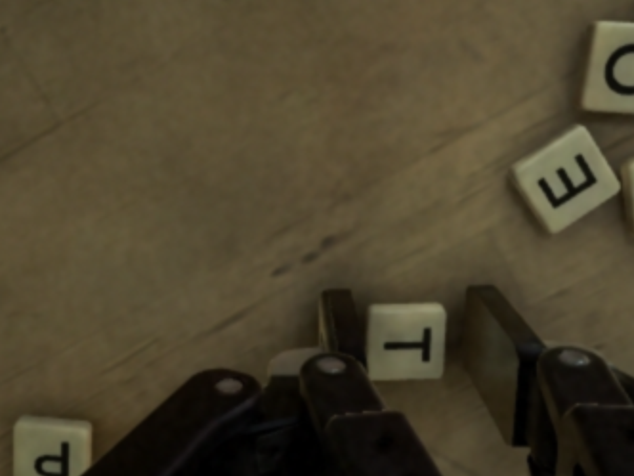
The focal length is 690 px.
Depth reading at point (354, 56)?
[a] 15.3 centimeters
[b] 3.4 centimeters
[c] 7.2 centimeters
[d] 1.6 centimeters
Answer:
a
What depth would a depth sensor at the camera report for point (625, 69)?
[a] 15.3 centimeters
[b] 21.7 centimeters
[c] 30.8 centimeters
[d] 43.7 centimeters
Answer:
a
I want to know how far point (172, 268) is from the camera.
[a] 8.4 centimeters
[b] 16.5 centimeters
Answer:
b
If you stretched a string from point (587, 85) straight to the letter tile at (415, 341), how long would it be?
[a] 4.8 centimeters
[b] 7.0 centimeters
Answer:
b
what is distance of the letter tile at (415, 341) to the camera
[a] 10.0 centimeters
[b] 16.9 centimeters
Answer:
b
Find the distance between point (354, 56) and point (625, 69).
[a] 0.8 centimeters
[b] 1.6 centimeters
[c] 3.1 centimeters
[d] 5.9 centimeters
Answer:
d
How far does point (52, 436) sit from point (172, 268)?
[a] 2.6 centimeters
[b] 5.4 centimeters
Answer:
b
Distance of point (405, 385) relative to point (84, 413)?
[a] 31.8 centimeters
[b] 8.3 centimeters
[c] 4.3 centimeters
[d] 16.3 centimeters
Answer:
b
